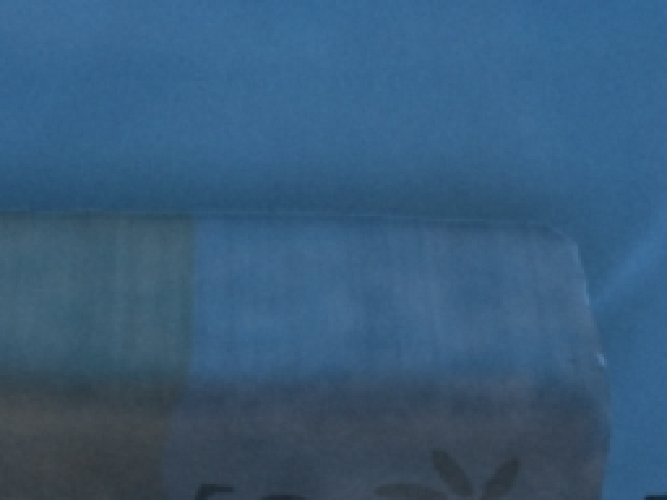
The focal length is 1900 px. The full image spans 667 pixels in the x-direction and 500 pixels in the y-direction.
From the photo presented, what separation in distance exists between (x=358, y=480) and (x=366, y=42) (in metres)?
0.03

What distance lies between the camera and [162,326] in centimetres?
12.8

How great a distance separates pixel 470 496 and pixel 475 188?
0.02 metres

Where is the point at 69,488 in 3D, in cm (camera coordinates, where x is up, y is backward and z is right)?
(-1.6, -13.1, -1.8)

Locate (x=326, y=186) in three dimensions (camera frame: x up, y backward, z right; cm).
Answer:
(0.5, -14.0, 0.0)

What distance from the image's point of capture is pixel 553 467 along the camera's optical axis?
0.433 ft

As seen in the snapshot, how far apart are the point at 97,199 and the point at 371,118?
21 mm

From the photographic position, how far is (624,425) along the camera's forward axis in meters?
0.16

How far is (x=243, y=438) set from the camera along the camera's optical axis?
5.06 inches

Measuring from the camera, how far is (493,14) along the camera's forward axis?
5.15 inches

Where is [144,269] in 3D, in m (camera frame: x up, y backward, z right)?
(-0.001, -0.133, -0.013)

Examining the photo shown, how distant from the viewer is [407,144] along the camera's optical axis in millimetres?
138

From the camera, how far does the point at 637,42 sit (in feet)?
0.44

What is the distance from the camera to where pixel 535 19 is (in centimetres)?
13.1

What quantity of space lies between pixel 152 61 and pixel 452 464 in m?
0.03

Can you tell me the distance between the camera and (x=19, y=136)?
135mm
